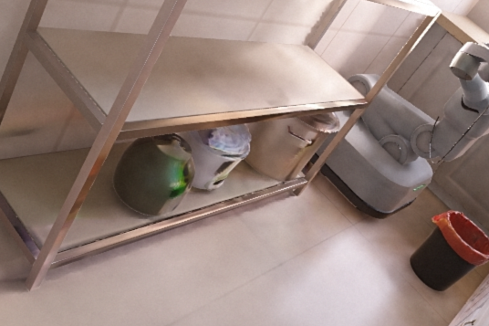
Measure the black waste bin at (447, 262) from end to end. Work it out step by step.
Actual size ~ 21.2 cm
Endpoints: (420, 244), (457, 281)
Size in pixels = sqrt((457 - 420)**2 + (281 - 244)**2) = 52 px
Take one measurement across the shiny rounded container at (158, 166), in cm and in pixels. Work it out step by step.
Actual size ~ 24.9 cm
Endpoints: (131, 208), (179, 136)
Size in pixels = sqrt((179 - 131)**2 + (208 - 136)**2) = 87 px
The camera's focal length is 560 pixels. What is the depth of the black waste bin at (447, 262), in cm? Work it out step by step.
Distance from the camera = focal length * actual size / size in pixels = 560 * 21.2 / 52 = 228.3 cm
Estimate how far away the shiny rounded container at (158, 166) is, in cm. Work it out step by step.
Distance from the camera = focal length * actual size / size in pixels = 560 * 24.9 / 87 = 160.3 cm
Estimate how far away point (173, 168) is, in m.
1.580
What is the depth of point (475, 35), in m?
3.084
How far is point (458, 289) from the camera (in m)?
2.559
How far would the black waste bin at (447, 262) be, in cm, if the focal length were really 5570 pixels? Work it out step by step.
Distance from the camera = focal length * actual size / size in pixels = 5570 * 21.2 / 52 = 2270.8 cm
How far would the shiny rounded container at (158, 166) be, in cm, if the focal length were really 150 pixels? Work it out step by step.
Distance from the camera = focal length * actual size / size in pixels = 150 * 24.9 / 87 = 42.9 cm
